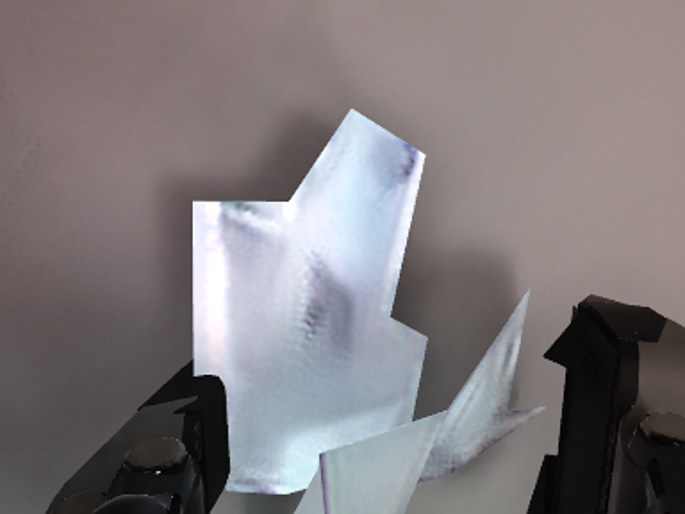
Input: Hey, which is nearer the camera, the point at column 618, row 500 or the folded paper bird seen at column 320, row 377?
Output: The point at column 618, row 500 sits closer.
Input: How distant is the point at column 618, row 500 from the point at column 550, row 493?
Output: 4.8 cm or so.
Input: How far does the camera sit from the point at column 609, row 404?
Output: It's 9.1 cm away.
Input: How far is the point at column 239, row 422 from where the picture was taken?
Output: The point at column 239, row 422 sits about 12.1 cm away.
